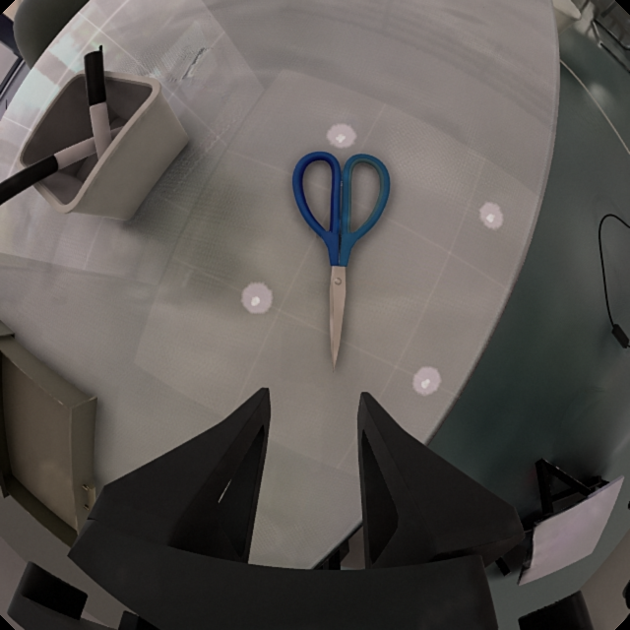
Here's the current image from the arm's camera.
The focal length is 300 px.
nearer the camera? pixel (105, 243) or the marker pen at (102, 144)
The marker pen at (102, 144)
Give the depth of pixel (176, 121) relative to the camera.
Roughly 164 mm
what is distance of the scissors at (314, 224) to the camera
Roughly 193 mm
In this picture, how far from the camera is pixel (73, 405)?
Roughly 186 mm
